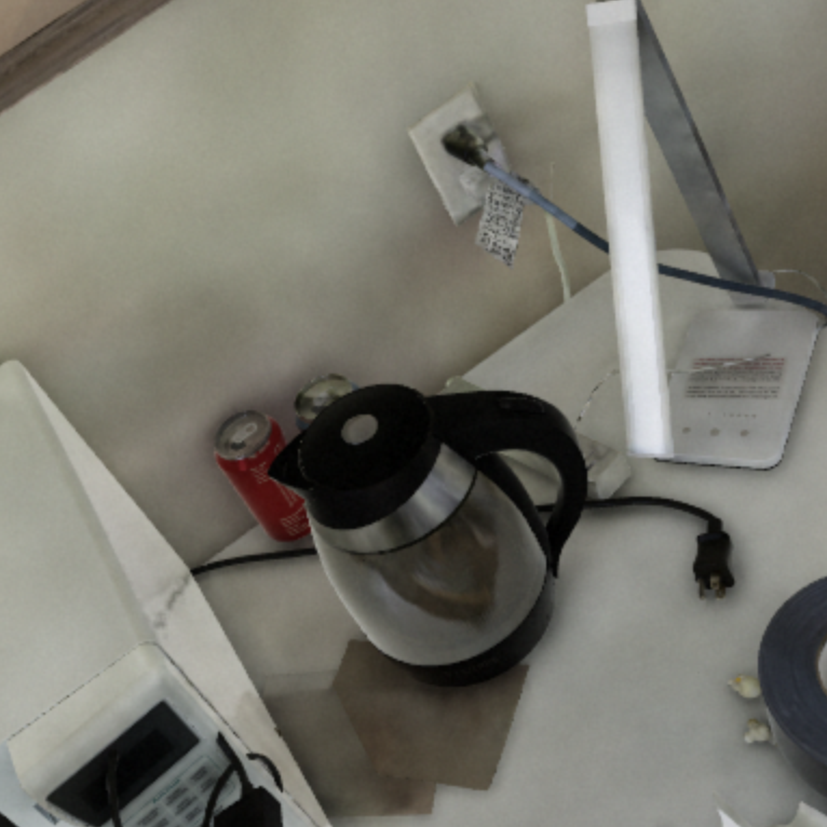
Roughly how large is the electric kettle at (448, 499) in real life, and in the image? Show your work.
Actual span ≈ 22.9 cm
Edges: (382, 384), (531, 642)
Span in pixels = √((531 - 382)² + (642 - 384)²) = 298 px
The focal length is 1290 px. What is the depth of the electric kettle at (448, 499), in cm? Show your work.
Depth = focal length · actual span / span in pixels = 1290 · 22.9 / 298 = 99.1 cm
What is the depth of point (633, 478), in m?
1.076
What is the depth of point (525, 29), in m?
1.128
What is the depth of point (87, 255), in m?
1.047
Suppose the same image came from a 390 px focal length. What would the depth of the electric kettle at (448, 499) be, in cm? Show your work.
Depth = focal length · actual span / span in pixels = 390 · 22.9 / 298 = 30.0 cm
